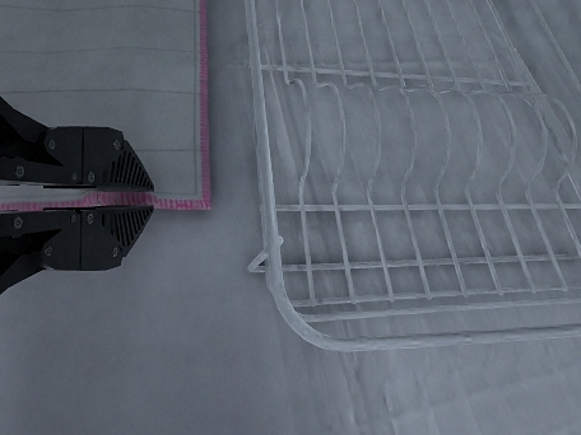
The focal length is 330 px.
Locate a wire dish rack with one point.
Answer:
[559, 331]

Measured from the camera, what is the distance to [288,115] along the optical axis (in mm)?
280

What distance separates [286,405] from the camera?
0.22 metres

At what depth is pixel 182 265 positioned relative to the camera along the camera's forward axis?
0.721 feet

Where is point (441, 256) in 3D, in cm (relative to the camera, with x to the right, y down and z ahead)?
(11.6, 2.8, 27.9)

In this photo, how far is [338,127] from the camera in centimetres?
29.0

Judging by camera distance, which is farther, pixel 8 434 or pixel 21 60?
pixel 21 60

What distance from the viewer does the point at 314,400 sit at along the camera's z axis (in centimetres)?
22.1

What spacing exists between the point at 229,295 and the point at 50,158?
14.7 centimetres

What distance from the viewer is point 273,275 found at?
13.8cm

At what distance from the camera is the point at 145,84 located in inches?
9.00

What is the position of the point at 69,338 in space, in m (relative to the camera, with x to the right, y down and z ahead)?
(-0.134, 0.073, 0.189)

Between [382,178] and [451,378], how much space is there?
0.490 feet

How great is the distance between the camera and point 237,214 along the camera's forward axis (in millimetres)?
241

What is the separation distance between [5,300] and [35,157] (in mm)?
136

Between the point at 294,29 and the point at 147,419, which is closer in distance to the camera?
the point at 147,419

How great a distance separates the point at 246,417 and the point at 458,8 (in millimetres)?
466

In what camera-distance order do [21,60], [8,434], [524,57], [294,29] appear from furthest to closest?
[524,57], [294,29], [21,60], [8,434]
